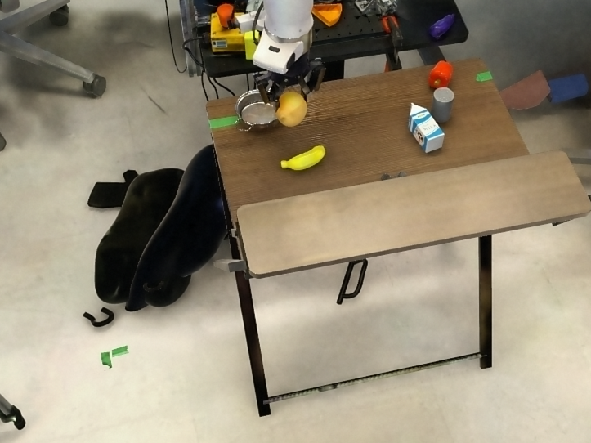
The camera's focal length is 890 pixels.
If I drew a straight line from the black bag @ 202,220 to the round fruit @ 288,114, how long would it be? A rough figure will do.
0.5 m
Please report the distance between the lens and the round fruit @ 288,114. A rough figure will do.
1.8 m
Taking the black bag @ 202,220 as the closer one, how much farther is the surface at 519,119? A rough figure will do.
0.6 m
